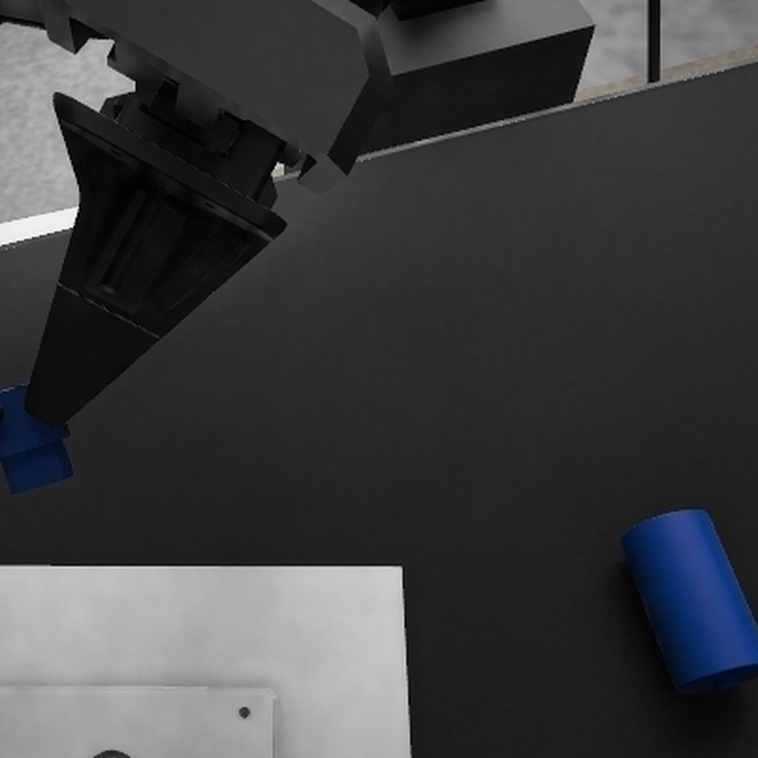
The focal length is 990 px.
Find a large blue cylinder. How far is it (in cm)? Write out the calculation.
Pixel: (702, 644)
Edges: (656, 517), (729, 688)
Span in the image = √((729 - 656)² + (688 - 517)²) = 186 px
Actual span ≈ 6.2 cm
Depth = focal length · actual span / span in the image = 990 · 6.2 / 186 = 33.0 cm
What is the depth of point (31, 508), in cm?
40.6
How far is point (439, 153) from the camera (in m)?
0.494
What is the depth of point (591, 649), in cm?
36.9
